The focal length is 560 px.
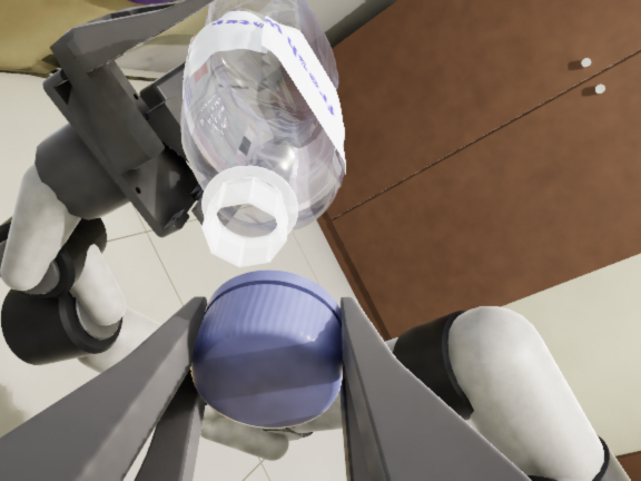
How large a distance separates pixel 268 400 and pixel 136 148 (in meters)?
0.208

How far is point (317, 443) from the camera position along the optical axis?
1492 millimetres

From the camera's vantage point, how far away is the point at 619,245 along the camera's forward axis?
1.584 meters

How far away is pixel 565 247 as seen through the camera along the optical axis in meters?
1.646

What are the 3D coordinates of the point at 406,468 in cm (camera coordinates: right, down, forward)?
(1.0, 2.8, 6.8)

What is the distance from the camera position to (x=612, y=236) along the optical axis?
1.587m

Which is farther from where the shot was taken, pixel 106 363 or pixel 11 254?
pixel 106 363

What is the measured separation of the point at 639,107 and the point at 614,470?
1.337 meters

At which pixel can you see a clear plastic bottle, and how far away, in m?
(289, 145), 0.194 m

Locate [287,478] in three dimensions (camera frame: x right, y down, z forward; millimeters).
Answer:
(-79, 573, 1348)

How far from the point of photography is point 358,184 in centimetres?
189.4

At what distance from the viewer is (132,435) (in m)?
0.083

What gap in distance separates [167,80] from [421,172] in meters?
1.480

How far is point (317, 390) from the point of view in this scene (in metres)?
0.115

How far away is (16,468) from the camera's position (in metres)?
0.067

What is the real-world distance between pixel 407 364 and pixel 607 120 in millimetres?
1355

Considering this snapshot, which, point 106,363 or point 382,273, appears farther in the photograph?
point 382,273

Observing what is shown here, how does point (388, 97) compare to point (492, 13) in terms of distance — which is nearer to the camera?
point (492, 13)
